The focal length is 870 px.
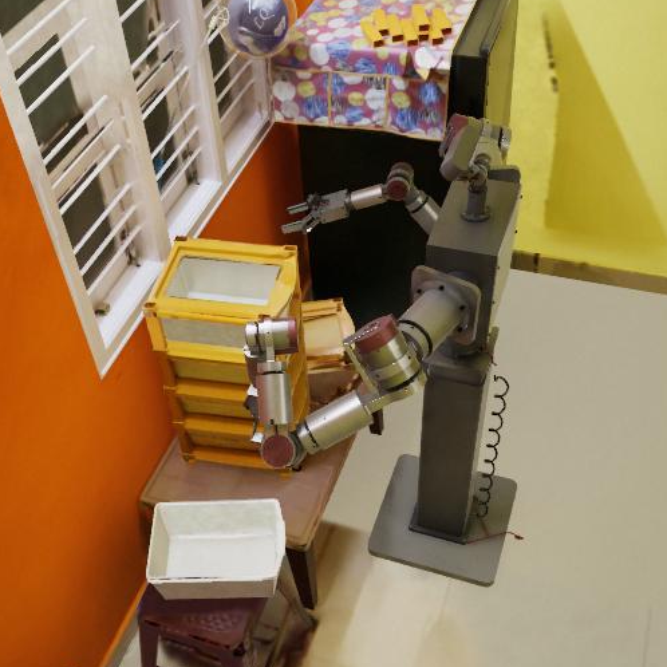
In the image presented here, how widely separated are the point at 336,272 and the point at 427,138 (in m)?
0.673

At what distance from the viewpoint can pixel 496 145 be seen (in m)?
2.335

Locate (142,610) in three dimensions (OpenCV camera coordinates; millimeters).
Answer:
(-505, 733, 2232)

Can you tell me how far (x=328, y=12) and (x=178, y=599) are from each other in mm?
1812

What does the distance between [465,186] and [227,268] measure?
26.55 inches

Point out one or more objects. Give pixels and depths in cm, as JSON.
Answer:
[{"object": "maroon plastic stool", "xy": [227, 630], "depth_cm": 218.5}, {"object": "nested white bins", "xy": [227, 528], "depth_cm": 236.1}, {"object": "purple balloon", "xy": [253, 10], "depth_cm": 239.8}]

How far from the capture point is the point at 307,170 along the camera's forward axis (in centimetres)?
293.1

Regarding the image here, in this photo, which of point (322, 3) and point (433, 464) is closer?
point (433, 464)

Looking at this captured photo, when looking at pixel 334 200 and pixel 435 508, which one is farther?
pixel 435 508

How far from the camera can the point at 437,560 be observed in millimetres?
2790

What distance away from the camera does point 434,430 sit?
2.498 m

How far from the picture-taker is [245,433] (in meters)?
2.460

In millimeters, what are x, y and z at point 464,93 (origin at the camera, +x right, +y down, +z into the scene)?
(371, -685, 2569)

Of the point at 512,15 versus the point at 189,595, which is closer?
the point at 189,595

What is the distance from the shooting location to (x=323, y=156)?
9.423ft

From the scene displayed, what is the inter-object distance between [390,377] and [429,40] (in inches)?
47.49

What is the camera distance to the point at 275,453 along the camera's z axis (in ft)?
5.968

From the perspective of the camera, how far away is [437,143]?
2710 millimetres
